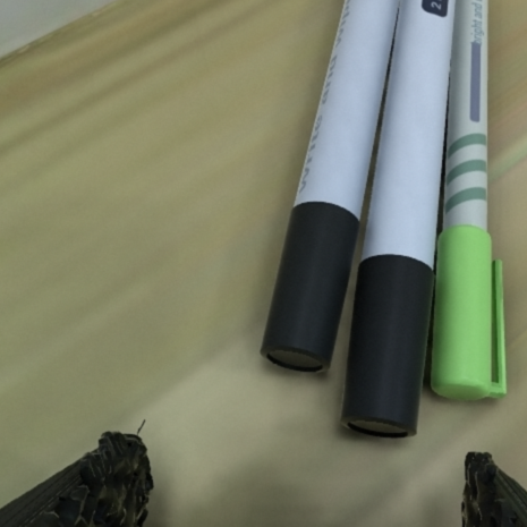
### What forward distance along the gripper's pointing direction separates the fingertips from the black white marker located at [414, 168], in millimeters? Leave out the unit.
62

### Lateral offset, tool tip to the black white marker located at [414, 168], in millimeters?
right: 23

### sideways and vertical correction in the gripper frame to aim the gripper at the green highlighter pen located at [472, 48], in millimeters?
right: 42 and up: 61

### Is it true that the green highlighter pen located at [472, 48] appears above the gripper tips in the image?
yes

